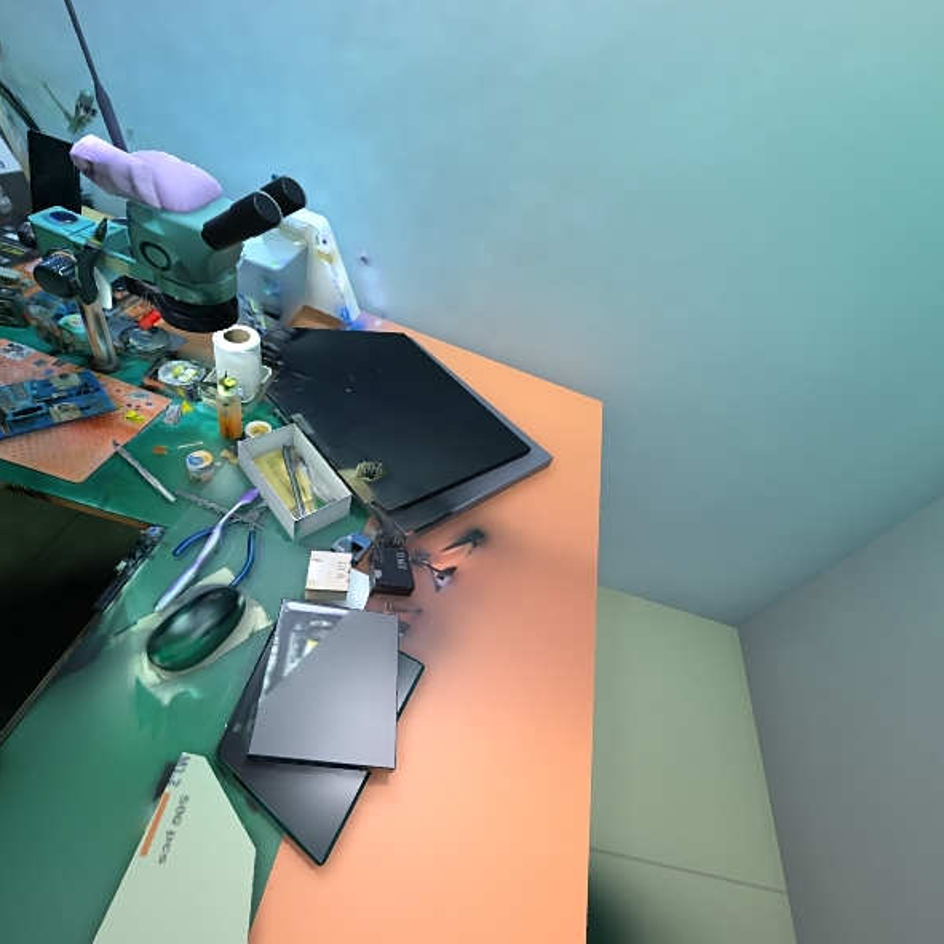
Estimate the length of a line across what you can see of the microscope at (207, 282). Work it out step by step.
True size ≈ 15.9 cm
Opposite edges: (196, 209), (216, 332)
Size in the image = √((216 - 196)² + (332 - 209)²) = 125 px
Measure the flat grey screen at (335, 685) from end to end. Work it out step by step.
True size ≈ 14.4 cm
Opposite edges: (263, 678), (397, 692)
Size in the image = √((397 - 263)² + (692 - 678)²) = 135 px
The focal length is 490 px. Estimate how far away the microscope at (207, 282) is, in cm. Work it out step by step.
Distance from the camera = focal length × true size / size in the image = 490 × 15.9 / 125 = 62.3 cm
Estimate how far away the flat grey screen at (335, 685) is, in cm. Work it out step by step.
Distance from the camera = focal length × true size / size in the image = 490 × 14.4 / 135 = 52.3 cm
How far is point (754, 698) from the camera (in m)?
1.605
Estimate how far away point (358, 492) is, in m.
0.719
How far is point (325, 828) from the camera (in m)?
0.487
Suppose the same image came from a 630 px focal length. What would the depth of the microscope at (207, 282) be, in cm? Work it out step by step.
Distance from the camera = focal length × true size / size in the image = 630 × 15.9 / 125 = 80.1 cm
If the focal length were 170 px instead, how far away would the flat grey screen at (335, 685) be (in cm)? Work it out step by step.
Distance from the camera = focal length × true size / size in the image = 170 × 14.4 / 135 = 18.1 cm
